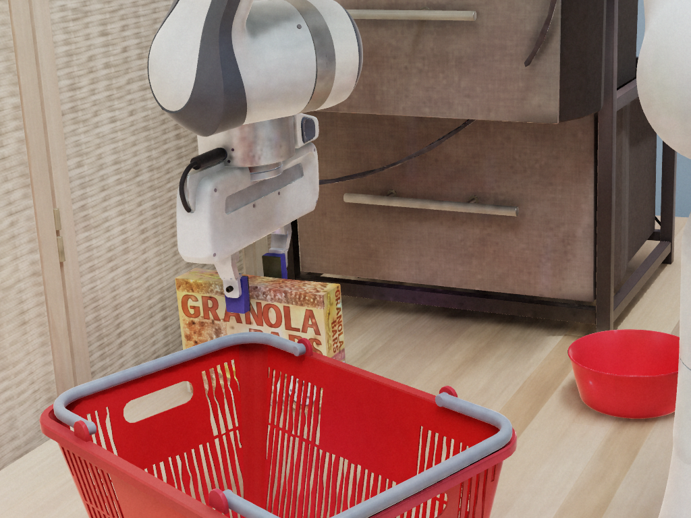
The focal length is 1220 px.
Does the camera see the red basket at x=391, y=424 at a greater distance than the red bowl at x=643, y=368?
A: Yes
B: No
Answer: B
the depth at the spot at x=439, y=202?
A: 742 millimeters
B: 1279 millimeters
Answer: B
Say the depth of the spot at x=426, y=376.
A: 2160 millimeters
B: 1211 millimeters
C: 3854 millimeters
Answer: B
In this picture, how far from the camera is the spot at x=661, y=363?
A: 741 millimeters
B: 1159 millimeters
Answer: B
